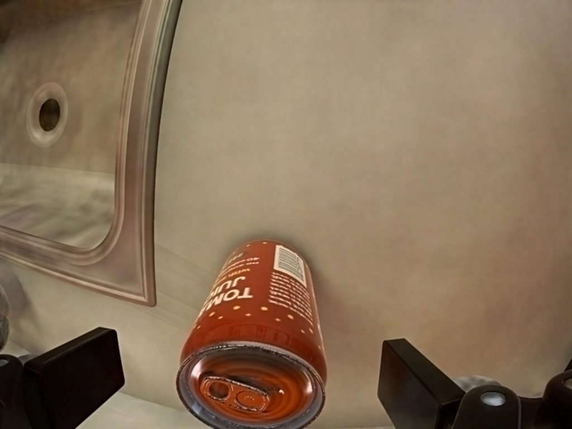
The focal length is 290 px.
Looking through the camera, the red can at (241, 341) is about 0.081 meters away.
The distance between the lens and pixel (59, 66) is 0.252 meters.
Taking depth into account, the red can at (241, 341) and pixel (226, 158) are 0.116 meters apart.
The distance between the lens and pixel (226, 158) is 0.168 meters.
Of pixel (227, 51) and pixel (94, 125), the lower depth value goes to pixel (227, 51).
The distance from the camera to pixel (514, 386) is 0.224 meters.
